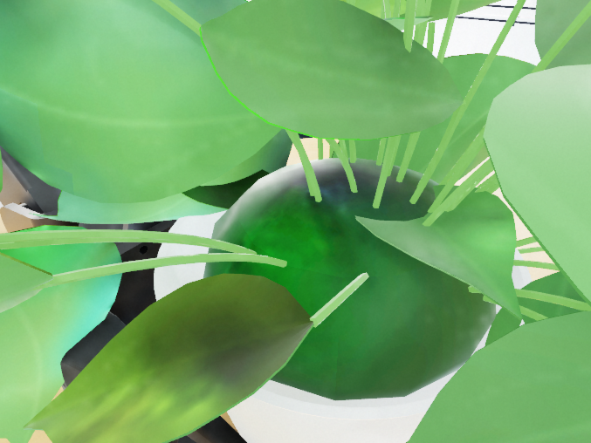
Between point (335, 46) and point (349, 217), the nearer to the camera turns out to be point (335, 46).
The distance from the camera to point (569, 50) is 3.0 inches.
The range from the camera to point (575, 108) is 1.6 inches.
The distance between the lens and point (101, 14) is 2.9 inches.
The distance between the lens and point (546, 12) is 3.0 inches.
